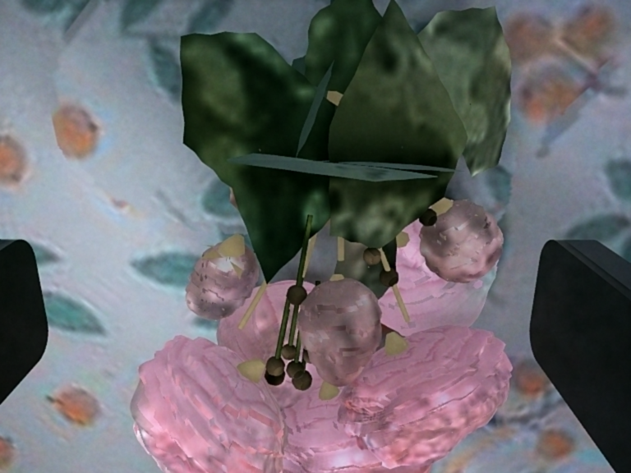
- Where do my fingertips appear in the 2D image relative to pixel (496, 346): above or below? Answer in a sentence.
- The fingertips appear above pixel (496, 346) in the 2D image.
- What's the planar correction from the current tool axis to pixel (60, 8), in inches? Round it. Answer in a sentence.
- In the tool frame, pointing the fingers straight at pixel (60, 8) calls for a shift of 4 in to the left and 2 in up.
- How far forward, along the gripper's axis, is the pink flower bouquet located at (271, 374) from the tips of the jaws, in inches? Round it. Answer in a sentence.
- The along-axis distance from the fingertips to the pink flower bouquet located at (271, 374) works out to 3 in.
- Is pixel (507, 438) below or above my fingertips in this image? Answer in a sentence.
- Pixel (507, 438) appears below the fingertips in the image.
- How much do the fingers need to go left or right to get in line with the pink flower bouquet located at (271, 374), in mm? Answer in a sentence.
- The lateral move that lines the hand up with the pink flower bouquet located at (271, 374) is 10 mm to the left.
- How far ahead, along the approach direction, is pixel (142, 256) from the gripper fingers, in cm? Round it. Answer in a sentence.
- The fingertips would come level with pixel (142, 256) after a forward move of 15 cm.
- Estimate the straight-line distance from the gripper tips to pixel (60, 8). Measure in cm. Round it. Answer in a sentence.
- The separation between the fingertips and pixel (60, 8) measures 20 cm.
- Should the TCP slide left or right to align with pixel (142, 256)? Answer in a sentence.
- Pixel (142, 256) is positioned to the gripper's left.
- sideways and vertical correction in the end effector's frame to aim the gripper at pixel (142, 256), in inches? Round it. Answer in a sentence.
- Aligning the claw with pixel (142, 256) in the tool frame takes 3 in to the left and 2 in down.
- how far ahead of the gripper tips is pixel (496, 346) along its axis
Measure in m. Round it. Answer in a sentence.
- The gripper's remaining advance to be level with pixel (496, 346) is 0.08 m.
